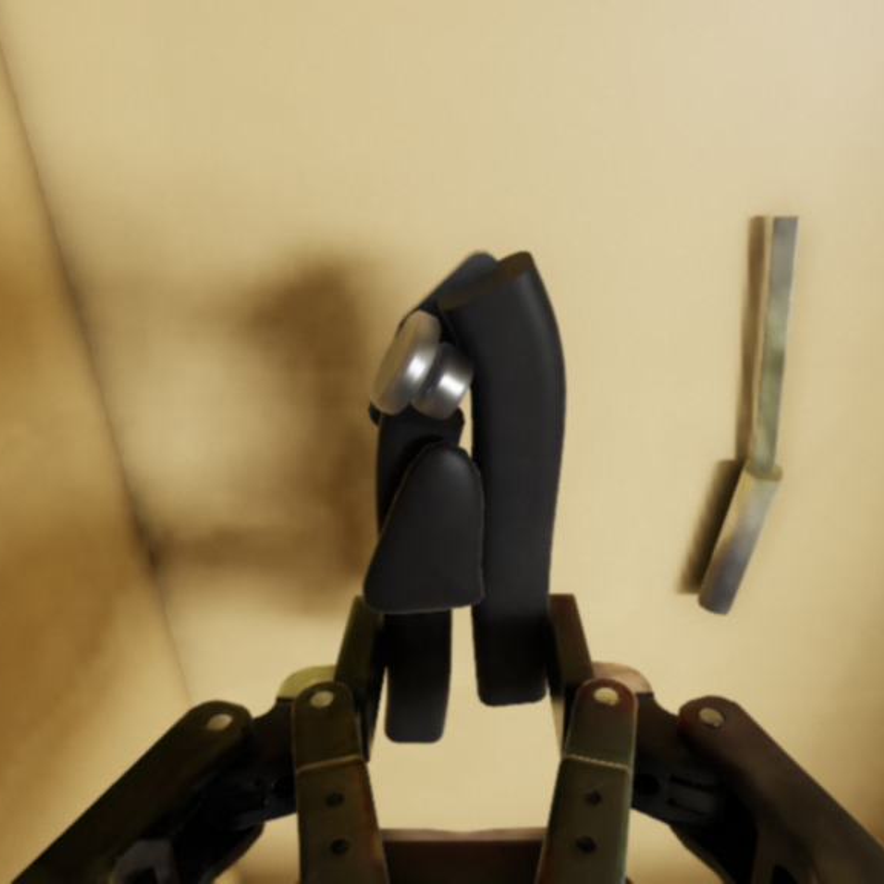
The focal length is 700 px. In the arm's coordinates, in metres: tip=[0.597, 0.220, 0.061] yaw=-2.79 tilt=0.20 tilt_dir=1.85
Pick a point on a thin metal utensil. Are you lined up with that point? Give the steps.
Thin metal utensil: at (728, 567)
Where the gripper would land: (468, 507)
Gap right in the image ≈ 0.084 m
Gap up in the image ≈ -0.013 m
Image right, in the arm's axes = (cos(yaw), sin(yaw)) = (cos(-2.79), sin(-2.79)) = (-0.939, -0.344)
Image up, in the arm's axes = (-sin(yaw), cos(yaw)) = (0.344, -0.939)
Move = gap right × image right + gap up × image up = 0.084 × (-0.939, -0.344) + (-0.013) × (0.344, -0.939) = (-0.083, -0.017) m
New position = tip + move = (0.597, 0.220) + (-0.083, -0.017) = (0.514, 0.203) m
Distance to move = √((-0.083)² + (-0.017)²) = 0.085 m
Lined up (within 0.02 m)? 0.085 ≥ 0.02, so no
